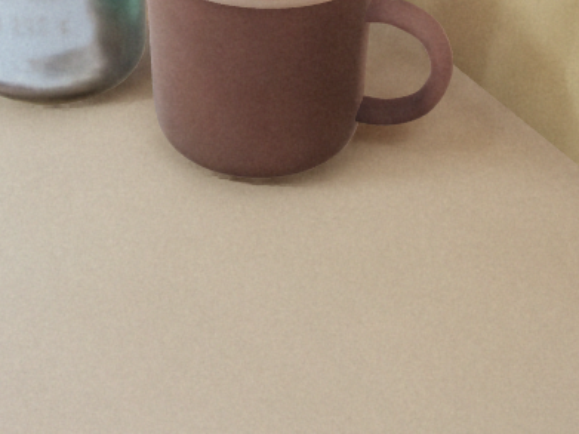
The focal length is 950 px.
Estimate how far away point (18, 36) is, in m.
0.401
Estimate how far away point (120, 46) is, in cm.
43.0
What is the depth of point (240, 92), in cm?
36.9
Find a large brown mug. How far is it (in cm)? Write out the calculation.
Pixel: (240, 68)
Edge pixels: (150, 45), (439, 22)
Size in the image = √((439 - 150)² + (45 - 22)²) = 290 px
True size ≈ 11.6 cm
Distance = focal length × true size / size in the image = 950 × 11.6 / 290 = 38.0 cm
